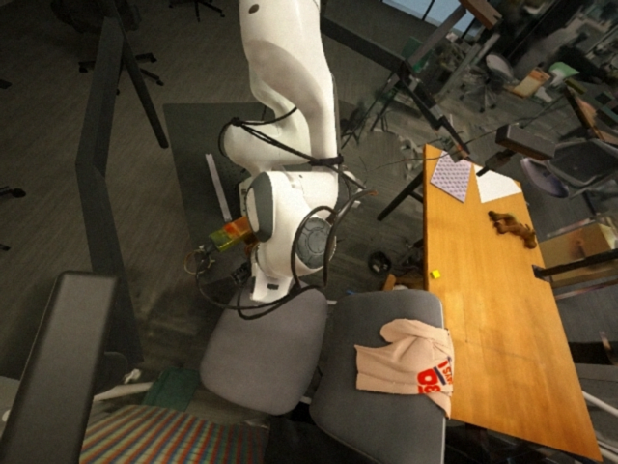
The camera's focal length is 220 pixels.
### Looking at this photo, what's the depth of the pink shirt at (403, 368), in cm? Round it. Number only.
59

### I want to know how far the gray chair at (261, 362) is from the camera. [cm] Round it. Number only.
88

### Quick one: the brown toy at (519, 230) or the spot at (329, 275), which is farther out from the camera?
spot at (329, 275)

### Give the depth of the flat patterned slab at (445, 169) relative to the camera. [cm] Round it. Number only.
114

